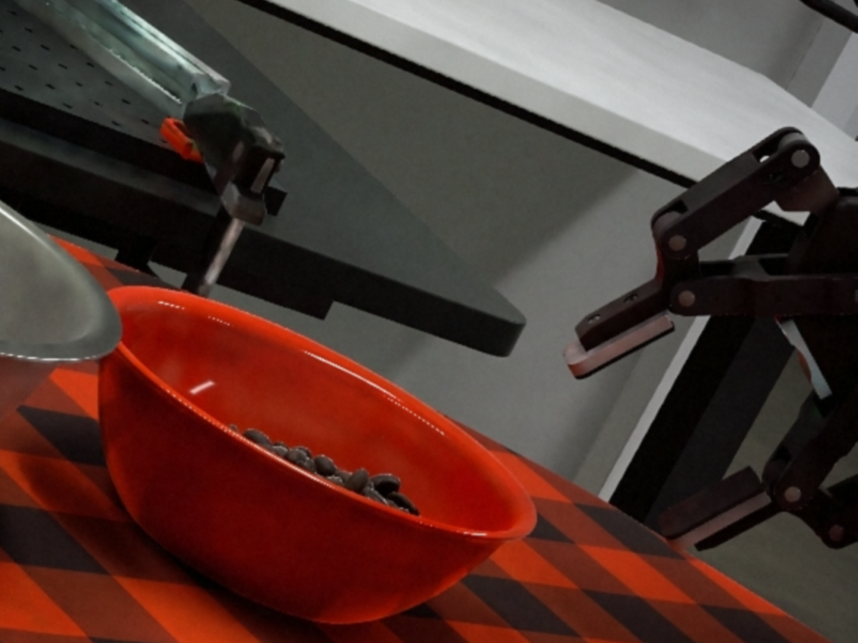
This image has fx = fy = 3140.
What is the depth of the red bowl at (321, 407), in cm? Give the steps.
True span ≈ 13.5 cm
Opposite edges: (97, 378), (475, 567)
Span in pixels = √((475 - 97)² + (567 - 378)²) = 423 px
Depth = focal length × true span / span in pixels = 3140 × 13.5 / 423 = 100.2 cm
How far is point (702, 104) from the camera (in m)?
2.92
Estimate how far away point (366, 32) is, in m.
2.48
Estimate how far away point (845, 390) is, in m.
1.03
